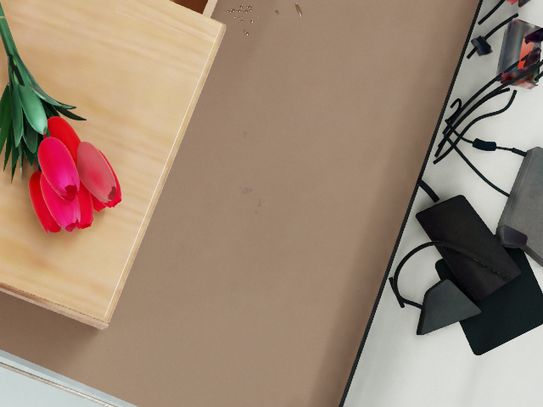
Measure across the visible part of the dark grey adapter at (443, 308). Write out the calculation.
True size ≈ 6.3 cm
Endpoints: (434, 284), (449, 324)
Size in pixels = √((449 − 434)² + (324 − 284)²) = 43 px
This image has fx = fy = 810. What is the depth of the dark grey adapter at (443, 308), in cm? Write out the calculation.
Distance = focal length × true size / size in pixels = 810 × 6.3 / 43 = 118.7 cm
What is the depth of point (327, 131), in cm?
125.6
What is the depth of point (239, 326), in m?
1.182
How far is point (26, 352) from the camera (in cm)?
112.1
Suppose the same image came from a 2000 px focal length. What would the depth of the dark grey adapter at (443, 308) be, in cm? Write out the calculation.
Distance = focal length × true size / size in pixels = 2000 × 6.3 / 43 = 293.0 cm
